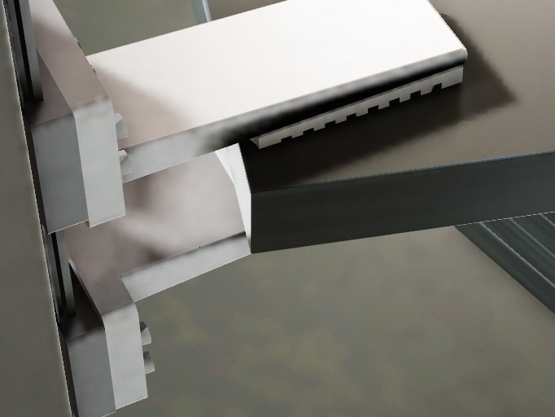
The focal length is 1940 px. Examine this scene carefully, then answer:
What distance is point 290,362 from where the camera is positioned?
27.56 inches

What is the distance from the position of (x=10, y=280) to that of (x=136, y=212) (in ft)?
0.137

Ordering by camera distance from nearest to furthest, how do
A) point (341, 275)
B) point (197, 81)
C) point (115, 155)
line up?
point (115, 155) < point (197, 81) < point (341, 275)

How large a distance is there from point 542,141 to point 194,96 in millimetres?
58

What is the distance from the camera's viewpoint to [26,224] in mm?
291

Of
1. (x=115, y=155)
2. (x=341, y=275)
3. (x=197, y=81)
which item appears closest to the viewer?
(x=115, y=155)

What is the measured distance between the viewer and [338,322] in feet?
2.339

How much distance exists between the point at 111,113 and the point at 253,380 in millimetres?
416

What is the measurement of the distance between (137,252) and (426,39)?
61 millimetres

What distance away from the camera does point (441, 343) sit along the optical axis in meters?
0.706

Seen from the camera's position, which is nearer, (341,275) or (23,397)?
(23,397)

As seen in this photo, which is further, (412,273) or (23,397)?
(412,273)

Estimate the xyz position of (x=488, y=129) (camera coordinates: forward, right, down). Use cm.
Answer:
(32.0, 3.5, -1.3)

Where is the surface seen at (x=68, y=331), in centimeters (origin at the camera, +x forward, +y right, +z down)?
(32.1, -3.4, 2.0)

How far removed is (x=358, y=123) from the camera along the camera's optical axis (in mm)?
321

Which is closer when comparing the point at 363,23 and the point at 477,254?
the point at 363,23

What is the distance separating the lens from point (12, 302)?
0.301 m

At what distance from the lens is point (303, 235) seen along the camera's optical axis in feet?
1.051

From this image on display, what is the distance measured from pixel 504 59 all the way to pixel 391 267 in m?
0.402

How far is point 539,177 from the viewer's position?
320 millimetres

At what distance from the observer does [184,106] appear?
0.311 m

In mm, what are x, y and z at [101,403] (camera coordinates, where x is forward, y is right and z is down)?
(334, -30, 34)
